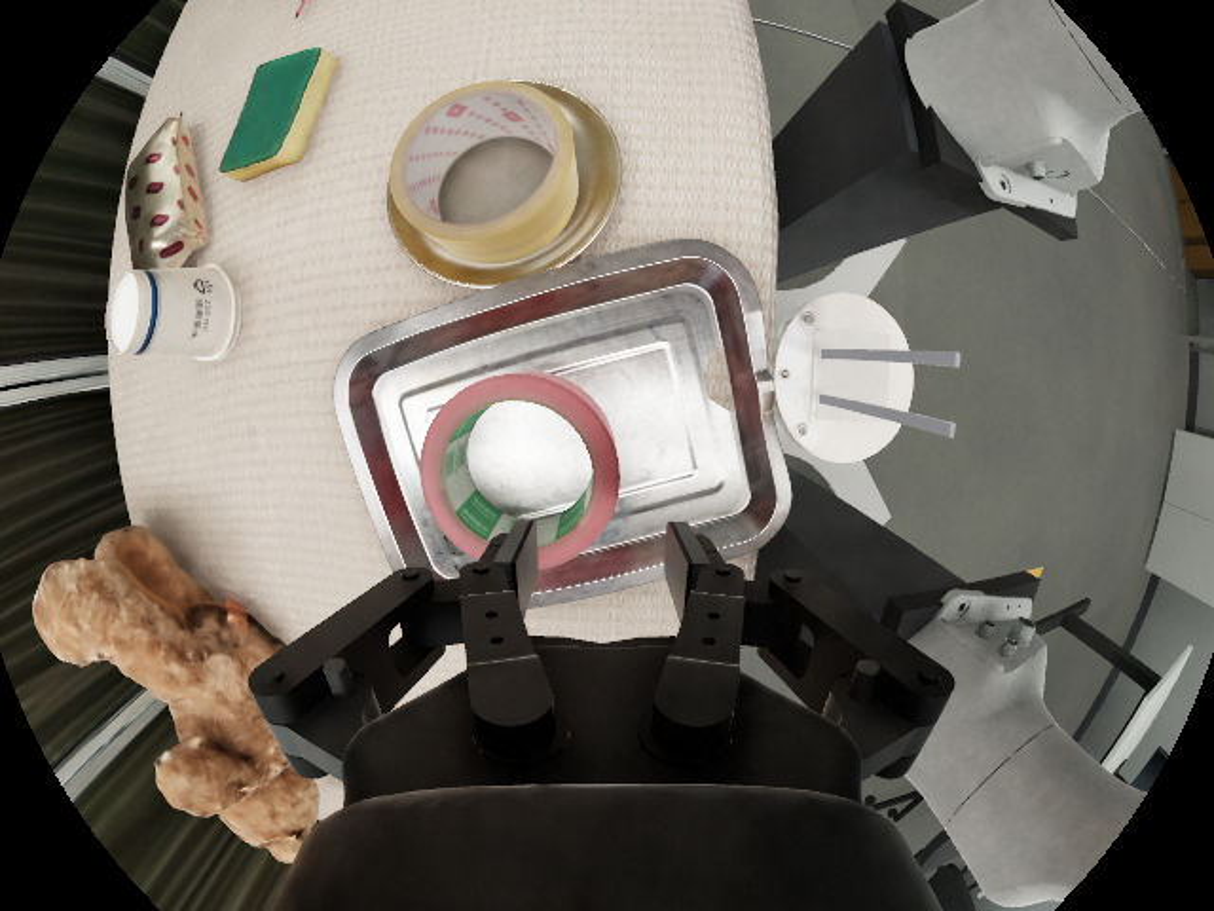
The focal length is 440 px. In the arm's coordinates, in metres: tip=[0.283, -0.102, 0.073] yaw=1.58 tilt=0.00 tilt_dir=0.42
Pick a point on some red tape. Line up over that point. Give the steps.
Red tape: at (444, 445)
Going straight down, the gripper lands at: (601, 496)
Error right in the picture ≈ -0.077 m
Error up in the picture ≈ 0.026 m
Picture right, in the arm's axes = (cos(yaw), sin(yaw)) = (cos(1.58), sin(1.58)) = (-0.009, 1.000)
Picture up, in the arm's axes = (-sin(yaw), cos(yaw)) = (-1.000, -0.009)
Move = error right × picture right + error up × picture up = -0.077 × (-0.009, 1.000) + 0.026 × (-1.000, -0.009) = (-0.025, -0.077) m
Goal = tip + move = (0.283, -0.102) + (-0.025, -0.077) = (0.258, -0.179) m
Distance to move = √((-0.025)² + (-0.077)²) = 0.081 m
Lined up to begin with (within 0.02 m)? 0.081 ≥ 0.02, so no
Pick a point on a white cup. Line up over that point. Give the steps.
White cup: at (184, 306)
Going straight down, the gripper lands at: (601, 496)
Error right in the picture ≈ -0.269 m
Error up in the picture ≈ 0.117 m
Picture right, in the arm's axes = (cos(yaw), sin(yaw)) = (cos(1.58), sin(1.58)) = (-0.009, 1.000)
Picture up, in the arm's axes = (-sin(yaw), cos(yaw)) = (-1.000, -0.009)
Move = error right × picture right + error up × picture up = -0.269 × (-0.009, 1.000) + 0.117 × (-1.000, -0.009) = (-0.115, -0.270) m
Goal = tip + move = (0.283, -0.102) + (-0.115, -0.270) = (0.168, -0.372) m
Distance to move = √((-0.115)² + (-0.270)²) = 0.293 m
Lined up to begin with (within 0.02 m)? 0.293 ≥ 0.02, so no
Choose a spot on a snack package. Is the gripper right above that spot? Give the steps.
Snack package: at (169, 224)
Going straight down, the gripper lands at: (601, 496)
Error right in the picture ≈ -0.320 m
Error up in the picture ≈ 0.190 m
Picture right, in the arm's axes = (cos(yaw), sin(yaw)) = (cos(1.58), sin(1.58)) = (-0.009, 1.000)
Picture up, in the arm's axes = (-sin(yaw), cos(yaw)) = (-1.000, -0.009)
Move = error right × picture right + error up × picture up = -0.320 × (-0.009, 1.000) + 0.190 × (-1.000, -0.009) = (-0.187, -0.322) m
Goal = tip + move = (0.283, -0.102) + (-0.187, -0.322) = (0.096, -0.424) m
Distance to move = √((-0.187)² + (-0.322)²) = 0.372 m
Lined up (within 0.02 m)? 0.372 ≥ 0.02, so no
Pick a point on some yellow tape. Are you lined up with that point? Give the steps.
Yellow tape: at (416, 158)
Going straight down, the gripper lands at: (601, 496)
Error right in the picture ≈ -0.097 m
Error up in the picture ≈ 0.176 m
Picture right, in the arm's axes = (cos(yaw), sin(yaw)) = (cos(1.58), sin(1.58)) = (-0.009, 1.000)
Picture up, in the arm's axes = (-sin(yaw), cos(yaw)) = (-1.000, -0.009)
Move = error right × picture right + error up × picture up = -0.097 × (-0.009, 1.000) + 0.176 × (-1.000, -0.009) = (-0.175, -0.099) m
Goal = tip + move = (0.283, -0.102) + (-0.175, -0.099) = (0.108, -0.201) m
Distance to move = √((-0.175)² + (-0.099)²) = 0.201 m
Lined up (within 0.02 m)? 0.201 ≥ 0.02, so no
